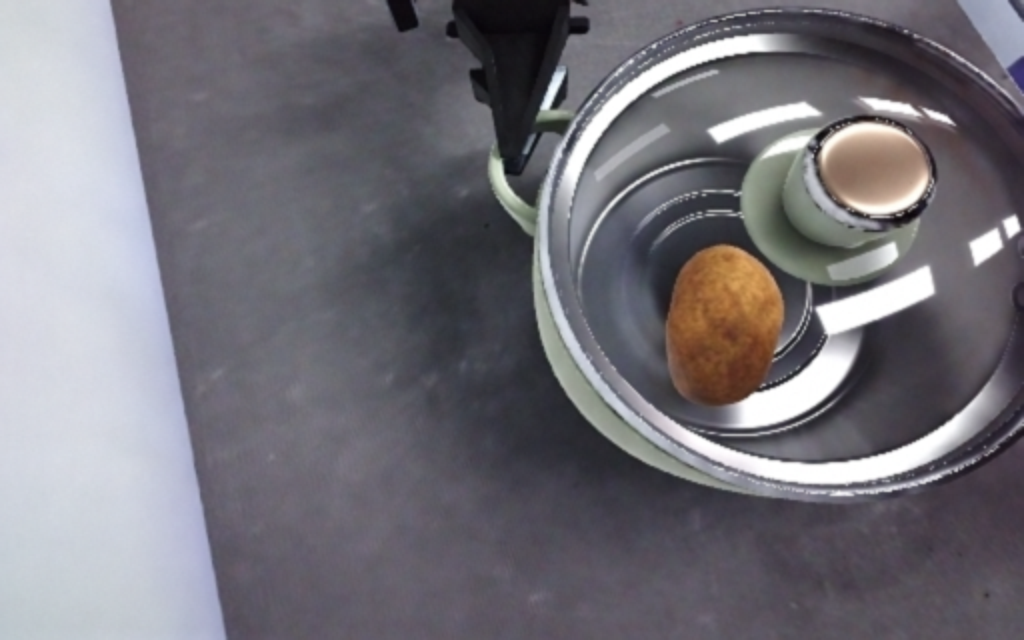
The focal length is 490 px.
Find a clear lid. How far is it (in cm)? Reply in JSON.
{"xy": [749, 319], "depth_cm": 19.8}
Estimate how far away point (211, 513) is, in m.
0.381
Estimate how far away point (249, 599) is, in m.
0.366
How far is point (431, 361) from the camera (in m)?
0.401
